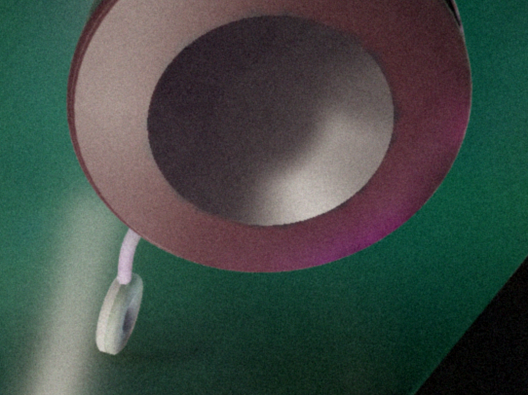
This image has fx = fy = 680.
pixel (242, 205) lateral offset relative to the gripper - left: 0.5cm
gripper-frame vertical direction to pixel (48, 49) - up
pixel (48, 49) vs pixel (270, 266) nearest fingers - pixel (270, 266)
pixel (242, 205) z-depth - 11.2cm
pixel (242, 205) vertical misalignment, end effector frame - up: 0.5cm
